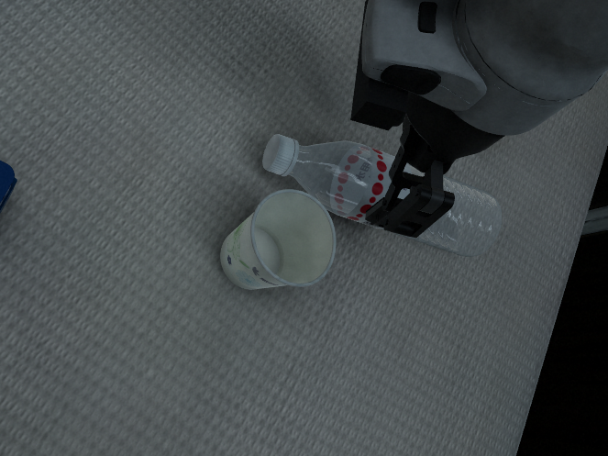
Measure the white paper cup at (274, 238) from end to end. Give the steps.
Physical size ≈ 9.1 cm
Opposite edges: (223, 241), (335, 235)
Apparent size = sqrt((335 - 223)^2 + (241 - 235)^2) = 112 px
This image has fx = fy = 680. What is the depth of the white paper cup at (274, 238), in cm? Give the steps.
Depth = focal length * physical size / apparent size = 680 * 9.1 / 112 = 55.2 cm
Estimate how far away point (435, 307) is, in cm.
63.5
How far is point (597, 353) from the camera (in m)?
0.961
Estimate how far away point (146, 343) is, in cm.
50.7
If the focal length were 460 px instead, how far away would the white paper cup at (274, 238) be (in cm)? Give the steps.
Depth = focal length * physical size / apparent size = 460 * 9.1 / 112 = 37.4 cm
